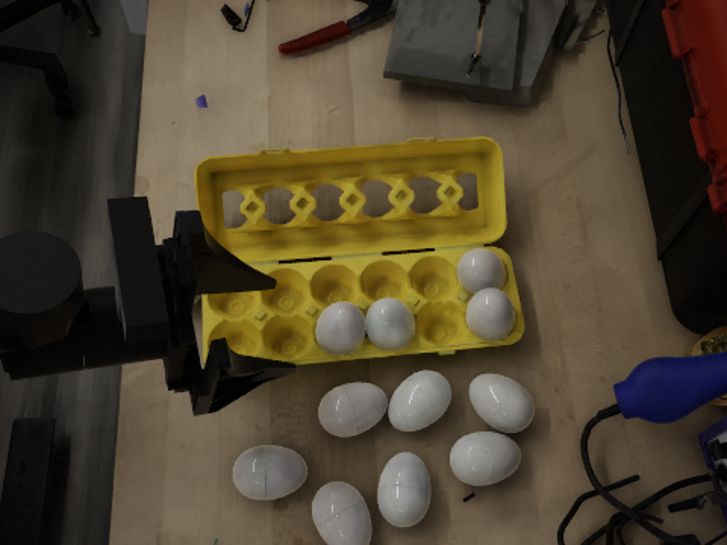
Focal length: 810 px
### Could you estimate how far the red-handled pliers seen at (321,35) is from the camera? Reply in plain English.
Estimated at 913mm.

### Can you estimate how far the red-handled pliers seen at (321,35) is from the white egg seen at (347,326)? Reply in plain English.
roughly 377mm

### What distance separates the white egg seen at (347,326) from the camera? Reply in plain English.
Depth: 707mm.

